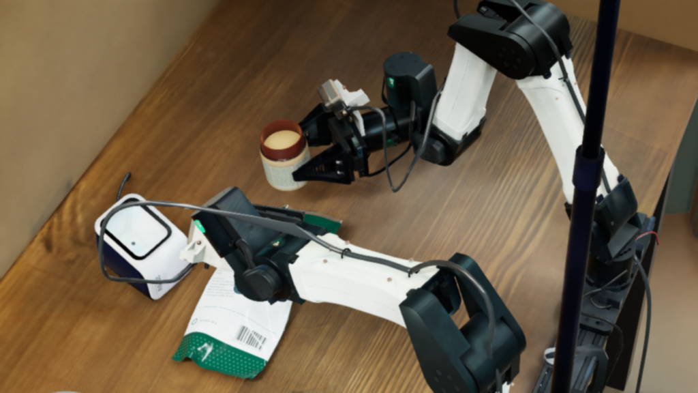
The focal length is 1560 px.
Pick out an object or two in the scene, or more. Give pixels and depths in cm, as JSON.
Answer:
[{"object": "beige cylindrical container", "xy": [292, 143], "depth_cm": 216.2}]

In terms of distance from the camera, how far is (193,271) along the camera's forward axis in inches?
85.68

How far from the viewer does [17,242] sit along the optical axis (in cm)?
218.5

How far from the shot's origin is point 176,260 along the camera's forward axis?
2.134 m

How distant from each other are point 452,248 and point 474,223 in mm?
60

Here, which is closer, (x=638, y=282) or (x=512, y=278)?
(x=512, y=278)

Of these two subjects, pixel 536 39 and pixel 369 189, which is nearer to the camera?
pixel 536 39

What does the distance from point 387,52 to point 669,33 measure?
455 mm

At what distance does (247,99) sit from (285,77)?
0.078 metres

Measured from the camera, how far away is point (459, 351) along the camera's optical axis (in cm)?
151.0

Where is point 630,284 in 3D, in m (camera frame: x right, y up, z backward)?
(0.382, -0.119, -2.115)

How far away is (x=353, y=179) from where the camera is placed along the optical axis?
2185mm

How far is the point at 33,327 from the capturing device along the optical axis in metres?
2.105

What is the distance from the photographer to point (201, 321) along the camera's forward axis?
208.1 centimetres

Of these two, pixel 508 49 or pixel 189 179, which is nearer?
pixel 508 49

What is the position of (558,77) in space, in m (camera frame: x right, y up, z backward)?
(0.263, 0.149, -1.962)

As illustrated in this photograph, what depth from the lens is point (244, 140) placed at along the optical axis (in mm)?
2361

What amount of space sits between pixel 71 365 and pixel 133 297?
0.137 metres
